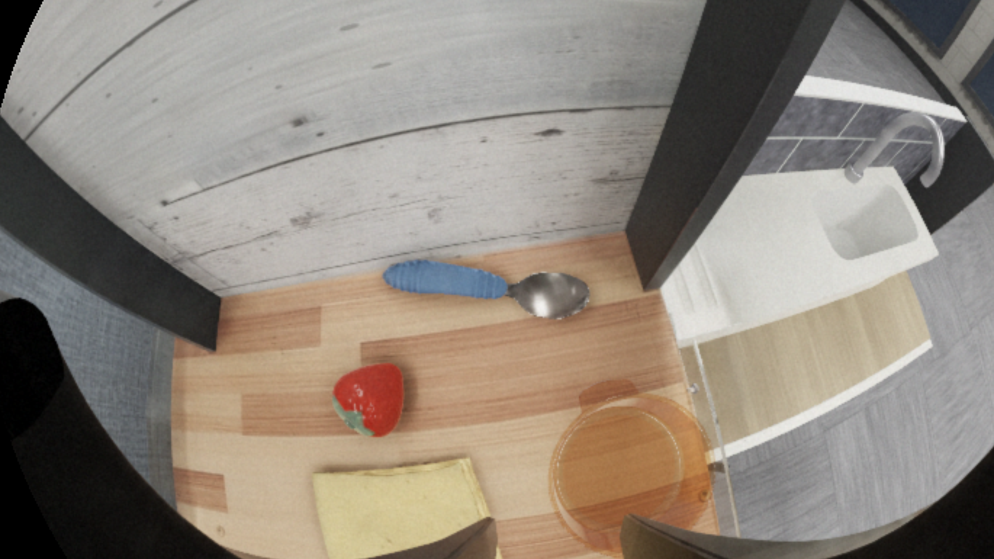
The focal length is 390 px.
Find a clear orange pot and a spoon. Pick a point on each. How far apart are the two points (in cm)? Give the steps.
Clear orange pot: at (620, 463), depth ≈ 20.0 cm
Spoon: at (453, 278), depth ≈ 23.3 cm
Gap across the image ≈ 14.7 cm
Depth gap = 23.3 - 20.0 = 3.3 cm
Distance = sqrt(gap across the image^2 + depth gap^2) = sqrt(14.7^2 + 3.3^2) = 15.1 cm
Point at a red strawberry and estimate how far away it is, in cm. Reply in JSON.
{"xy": [370, 394], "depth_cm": 18.5}
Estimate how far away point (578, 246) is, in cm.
26.4
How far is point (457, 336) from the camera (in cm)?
23.5
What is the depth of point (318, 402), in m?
0.21
